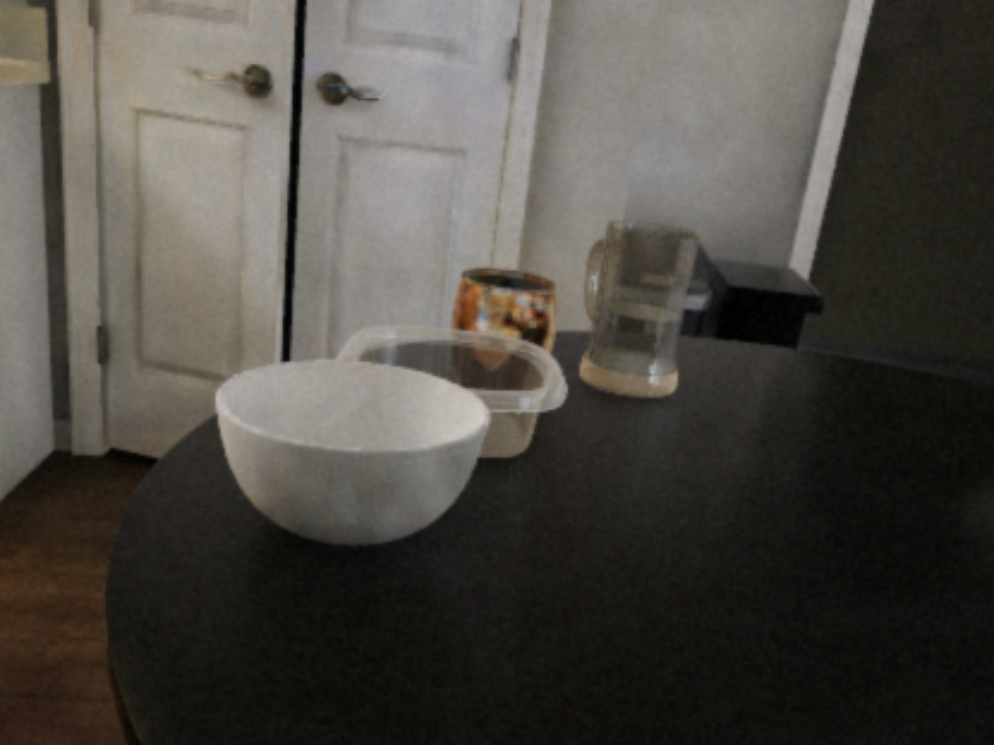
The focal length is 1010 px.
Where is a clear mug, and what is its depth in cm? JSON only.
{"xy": [640, 295], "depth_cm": 91.6}
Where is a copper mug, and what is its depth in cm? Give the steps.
Location: (506, 303)
Opposite edges: (455, 292), (555, 317)
Span in the image = √((555 - 455)² + (317 - 292)²) = 103 px
Actual span ≈ 9.0 cm
Depth = focal length × actual span / span in the image = 1010 × 9.0 / 103 = 88.3 cm
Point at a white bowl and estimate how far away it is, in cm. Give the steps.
Location: (389, 482)
Opposite edges: (222, 444), (476, 461)
Span in the image = √((476 - 222)² + (461 - 444)²) = 255 px
Actual span ≈ 14.3 cm
Depth = focal length × actual span / span in the image = 1010 × 14.3 / 255 = 56.6 cm
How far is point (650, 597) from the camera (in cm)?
58.8
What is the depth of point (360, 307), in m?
2.316
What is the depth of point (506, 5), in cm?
212.7
